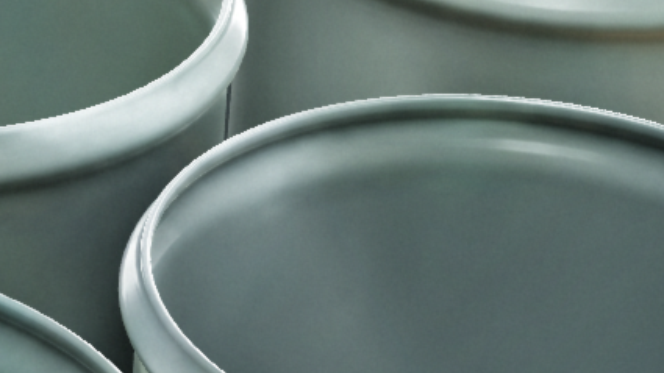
What is the direct line distance between the spot at (386, 337) and the spot at (371, 163) in centimetres?

2.6

how far away is the spot at (371, 163) from the camera in this shot
Answer in centimetres.

46.2

Give the depth of the spot at (366, 80) relative to the camera. Answer in centimetres.

50.3

